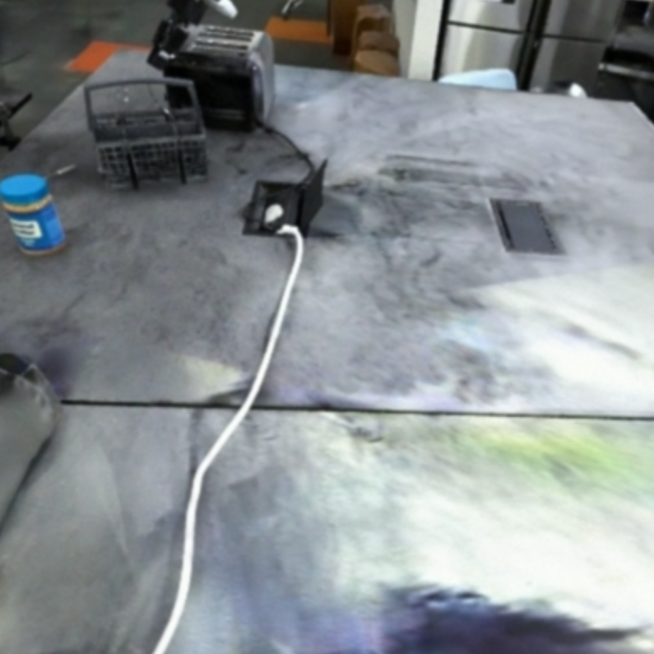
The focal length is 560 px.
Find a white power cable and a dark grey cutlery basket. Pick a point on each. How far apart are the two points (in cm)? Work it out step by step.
White power cable: at (179, 606), depth ≈ 60.6 cm
Dark grey cutlery basket: at (177, 138), depth ≈ 118.8 cm
Gap across the image ≈ 71.8 cm
Depth gap = 118.8 - 60.6 = 58.2 cm
Total distance = √(gap across the image² + depth gap²) = √(71.8² + 58.2²) = 92.4 cm
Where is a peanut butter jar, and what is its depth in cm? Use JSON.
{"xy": [34, 227], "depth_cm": 99.1}
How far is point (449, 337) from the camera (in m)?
1.006
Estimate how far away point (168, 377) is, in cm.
86.1
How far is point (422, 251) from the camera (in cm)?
119.5
